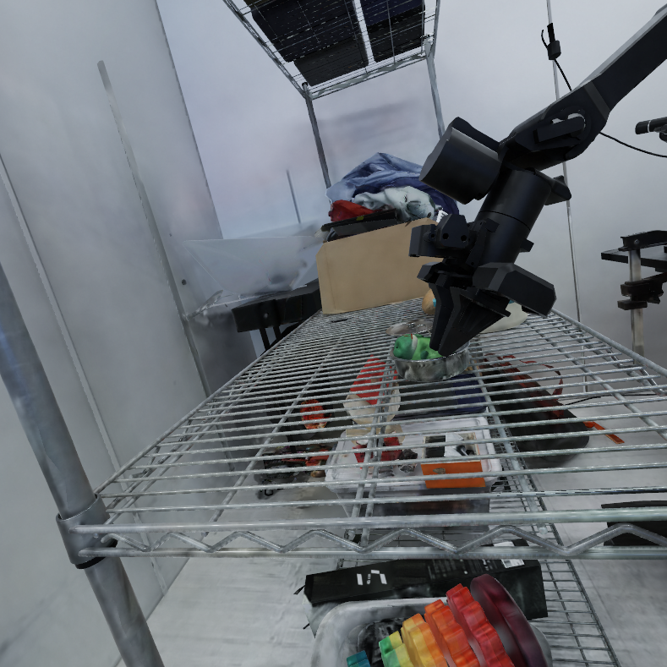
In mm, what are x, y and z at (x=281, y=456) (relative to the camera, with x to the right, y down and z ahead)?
(-47, 113, 326)

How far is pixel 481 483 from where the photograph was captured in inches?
30.41

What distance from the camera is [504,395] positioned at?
4.214ft

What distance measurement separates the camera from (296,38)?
992 mm

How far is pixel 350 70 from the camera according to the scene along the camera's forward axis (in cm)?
124.6

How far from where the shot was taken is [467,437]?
887 mm

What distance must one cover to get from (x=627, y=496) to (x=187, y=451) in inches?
50.27

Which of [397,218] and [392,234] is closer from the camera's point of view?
[392,234]

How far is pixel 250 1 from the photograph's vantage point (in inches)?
32.00

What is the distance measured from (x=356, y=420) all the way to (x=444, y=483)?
10.28 inches

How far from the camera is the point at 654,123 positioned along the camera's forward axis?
0.660 m

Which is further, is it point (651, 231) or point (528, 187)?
point (651, 231)

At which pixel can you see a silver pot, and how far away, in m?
[430, 374], 0.389 m

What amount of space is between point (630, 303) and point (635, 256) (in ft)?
0.275

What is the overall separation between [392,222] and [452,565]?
0.854 metres

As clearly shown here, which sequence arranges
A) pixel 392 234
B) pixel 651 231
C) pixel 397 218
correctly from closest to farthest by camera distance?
1. pixel 651 231
2. pixel 392 234
3. pixel 397 218

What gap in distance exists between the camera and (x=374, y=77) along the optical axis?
1.289 meters

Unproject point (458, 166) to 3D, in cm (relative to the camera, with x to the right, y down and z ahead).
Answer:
(12.3, -16.3, 31.4)
